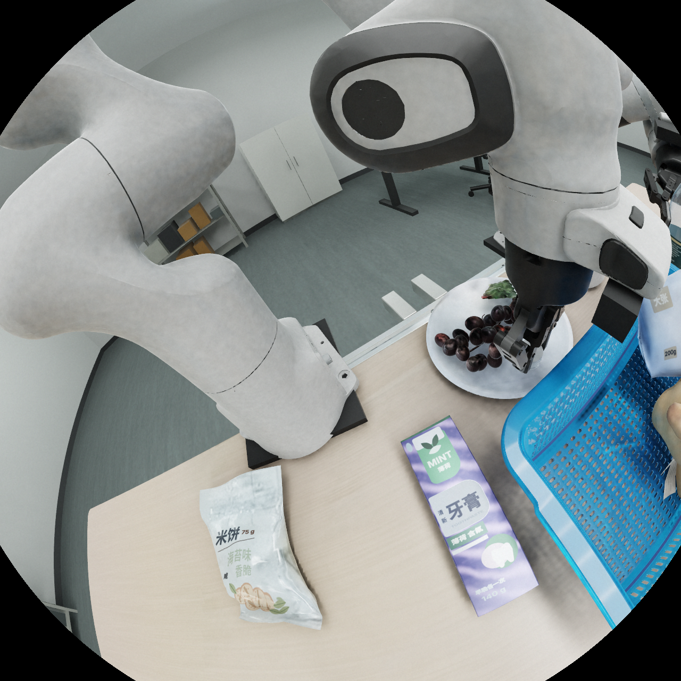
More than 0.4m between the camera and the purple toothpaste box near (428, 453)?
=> no
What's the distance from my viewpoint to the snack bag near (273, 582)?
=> 0.189m
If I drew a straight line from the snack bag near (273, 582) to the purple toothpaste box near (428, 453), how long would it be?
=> 0.203m
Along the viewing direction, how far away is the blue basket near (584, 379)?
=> 0.175m
